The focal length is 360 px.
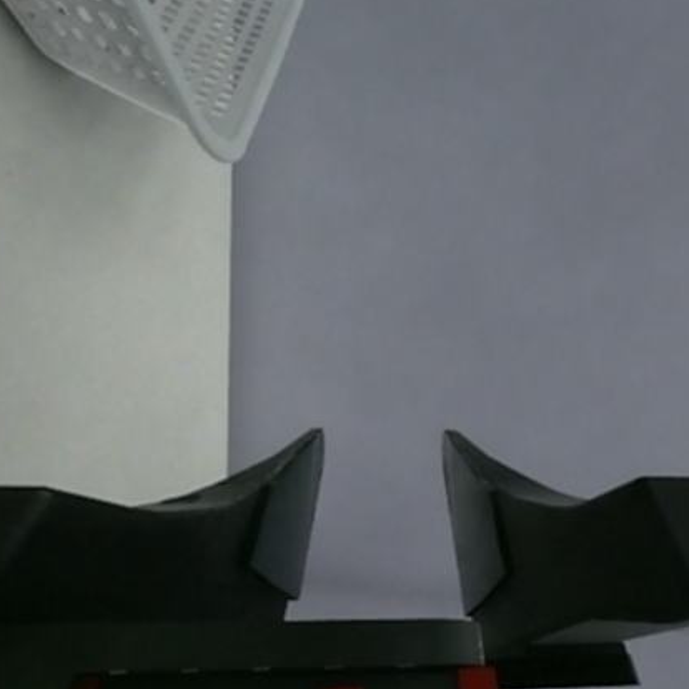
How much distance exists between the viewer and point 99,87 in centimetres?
33.3

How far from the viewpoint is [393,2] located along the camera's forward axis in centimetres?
47.0

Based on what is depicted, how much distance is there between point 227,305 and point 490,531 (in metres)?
0.472

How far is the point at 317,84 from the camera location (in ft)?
1.608

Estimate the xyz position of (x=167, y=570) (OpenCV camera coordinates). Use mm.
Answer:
(-25, 34, 52)

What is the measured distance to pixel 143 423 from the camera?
367 millimetres

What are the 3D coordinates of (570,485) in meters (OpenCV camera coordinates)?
(0.313, 0.197, 0.413)

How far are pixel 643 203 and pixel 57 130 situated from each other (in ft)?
1.769

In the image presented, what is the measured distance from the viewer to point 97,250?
32.6 cm

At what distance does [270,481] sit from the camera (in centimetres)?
8.9

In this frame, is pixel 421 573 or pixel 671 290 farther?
pixel 421 573

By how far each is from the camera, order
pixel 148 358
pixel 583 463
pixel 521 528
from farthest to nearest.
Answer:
1. pixel 583 463
2. pixel 148 358
3. pixel 521 528

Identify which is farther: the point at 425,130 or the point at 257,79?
the point at 425,130

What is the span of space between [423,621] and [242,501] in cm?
6.2

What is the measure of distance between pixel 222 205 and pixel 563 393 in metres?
0.474

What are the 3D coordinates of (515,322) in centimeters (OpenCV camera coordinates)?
(22.2, -2.1, 43.4)

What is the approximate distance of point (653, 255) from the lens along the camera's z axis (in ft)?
1.304

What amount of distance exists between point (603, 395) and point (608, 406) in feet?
0.057

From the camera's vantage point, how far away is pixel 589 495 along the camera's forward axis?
407 millimetres

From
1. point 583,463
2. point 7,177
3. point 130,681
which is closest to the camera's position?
point 130,681

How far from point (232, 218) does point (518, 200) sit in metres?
0.349

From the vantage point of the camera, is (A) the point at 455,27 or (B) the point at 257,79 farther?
(A) the point at 455,27

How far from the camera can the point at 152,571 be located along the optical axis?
1.95 inches
